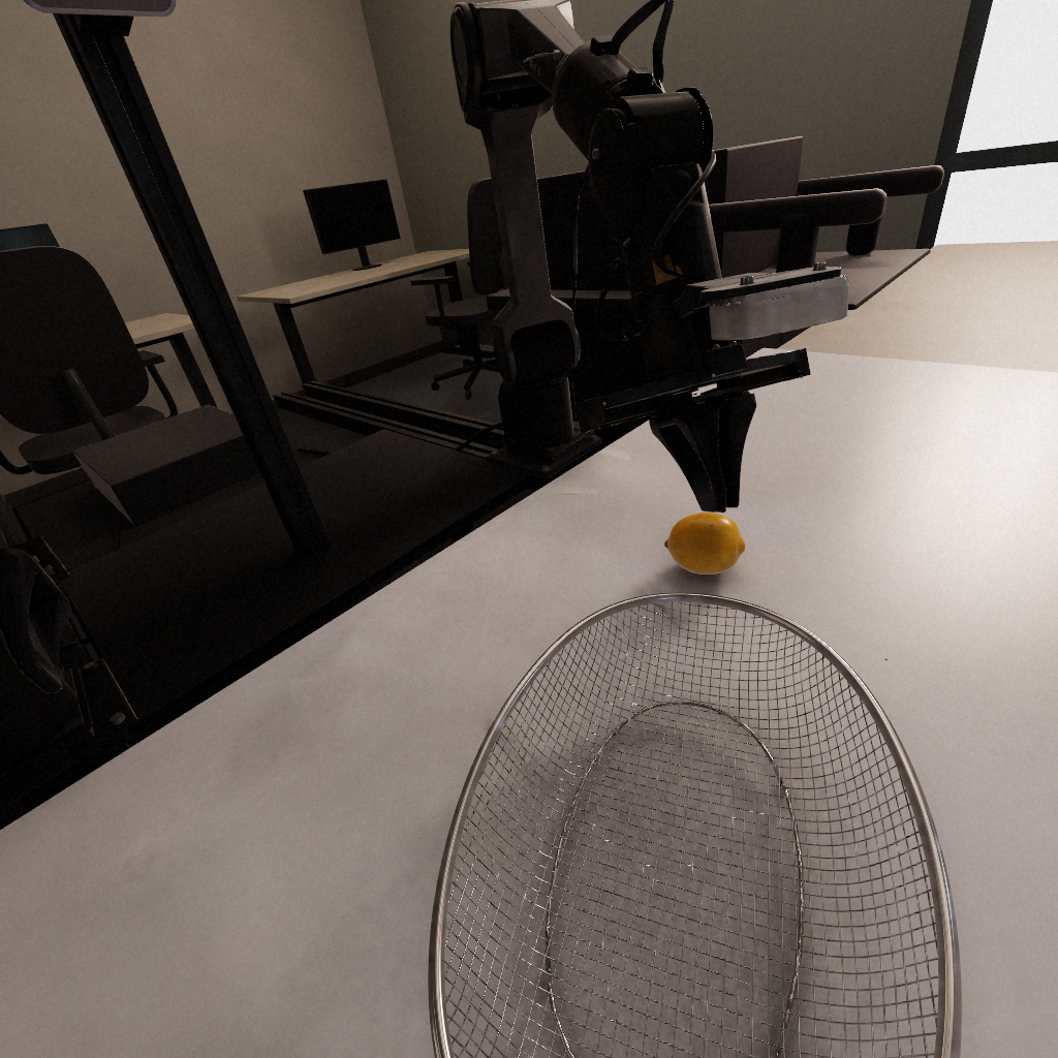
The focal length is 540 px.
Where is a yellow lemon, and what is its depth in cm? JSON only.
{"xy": [696, 552], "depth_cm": 47.6}
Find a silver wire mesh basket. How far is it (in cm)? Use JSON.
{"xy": [944, 943], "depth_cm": 20.4}
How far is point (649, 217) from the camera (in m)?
0.326
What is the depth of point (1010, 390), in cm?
74.6
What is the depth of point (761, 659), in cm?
41.5
